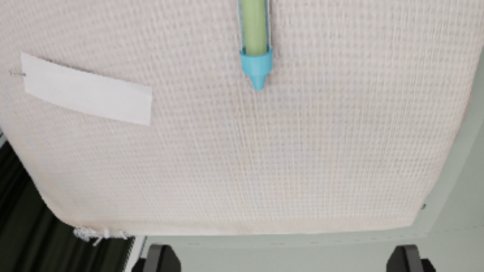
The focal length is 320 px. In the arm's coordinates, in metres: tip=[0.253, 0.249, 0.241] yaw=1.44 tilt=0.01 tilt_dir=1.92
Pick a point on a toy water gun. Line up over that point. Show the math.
Toy water gun: pixel (253, 55)
Going straight down, the gripper lands at: (283, 14)
Gap right in the image ≈ -0.030 m
Gap up in the image ≈ -0.031 m
Image right, in the arm's axes = (cos(yaw), sin(yaw)) = (cos(1.44), sin(1.44)) = (0.130, 0.991)
Image up, in the arm's axes = (-sin(yaw), cos(yaw)) = (-0.991, 0.130)
Move = gap right × image right + gap up × image up = -0.030 × (0.130, 0.991) + (-0.031) × (-0.991, 0.130) = (0.027, -0.034) m
Target = tip + move = (0.253, 0.249) + (0.027, -0.034) = (0.280, 0.215) m
Length of the move = √(0.027² + (-0.034)²) = 0.043 m
Lined up already (within 0.02 m)? 0.043 ≥ 0.02, so no
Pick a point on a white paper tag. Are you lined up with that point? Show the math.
White paper tag: pixel (47, 82)
Going straight down, the gripper lands at: (283, 14)
Gap right in the image ≈ -0.320 m
Gap up in the image ≈ -0.056 m
Image right, in the arm's axes = (cos(yaw), sin(yaw)) = (cos(1.44), sin(1.44)) = (0.130, 0.991)
Image up, in the arm's axes = (-sin(yaw), cos(yaw)) = (-0.991, 0.130)
Move = gap right × image right + gap up × image up = -0.320 × (0.130, 0.991) + (-0.056) × (-0.991, 0.130) = (0.014, -0.324) m
Target = tip + move = (0.253, 0.249) + (0.014, -0.324) = (0.267, -0.075) m
Length of the move = √(0.014² + (-0.324)²) = 0.324 m
Lined up (within 0.02 m)? 0.324 ≥ 0.02, so no
